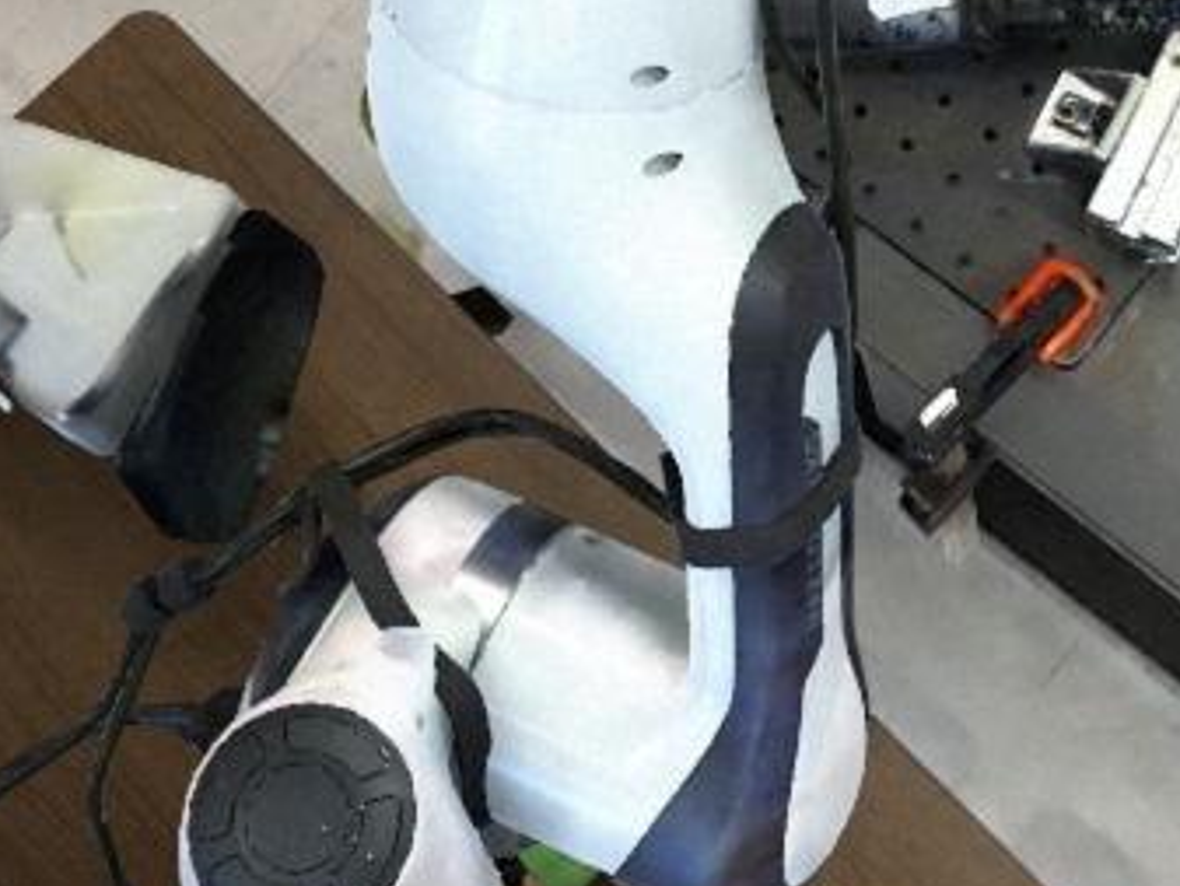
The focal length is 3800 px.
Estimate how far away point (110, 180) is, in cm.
148.8
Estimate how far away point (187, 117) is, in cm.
163.2
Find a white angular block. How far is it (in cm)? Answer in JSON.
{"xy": [190, 355], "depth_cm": 147.9}
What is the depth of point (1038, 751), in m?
2.253
